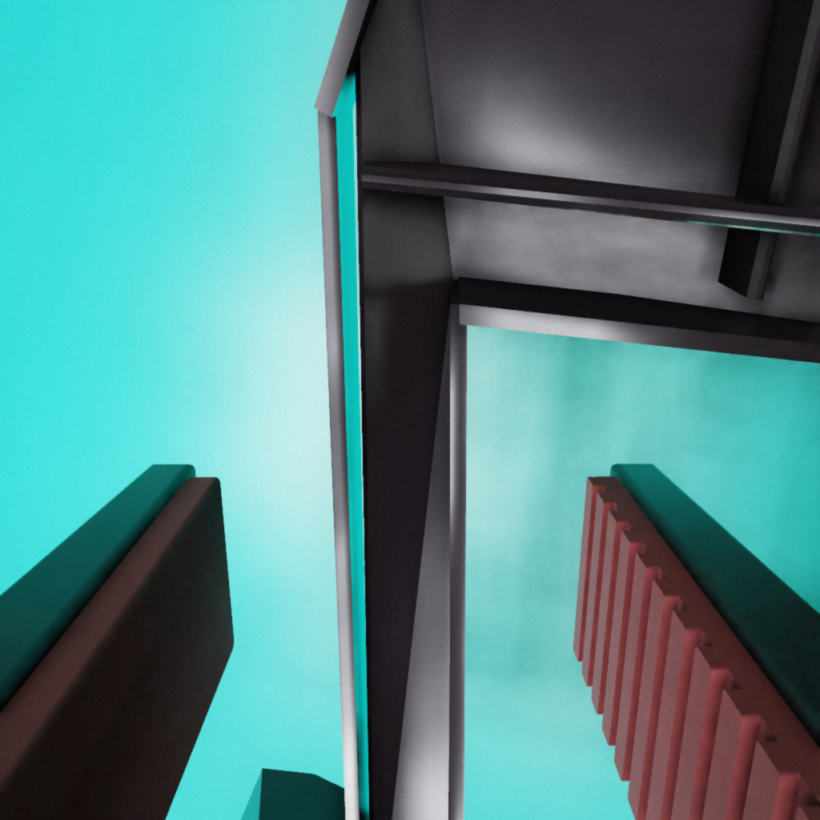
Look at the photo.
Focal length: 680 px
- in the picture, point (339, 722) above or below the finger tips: Below.
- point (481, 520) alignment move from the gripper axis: Right: 14 millimeters and down: 16 millimeters.
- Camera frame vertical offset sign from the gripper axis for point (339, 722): Down.
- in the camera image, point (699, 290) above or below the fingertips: Above.
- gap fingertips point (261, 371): 61 millimeters.
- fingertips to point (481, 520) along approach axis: 45 millimeters.
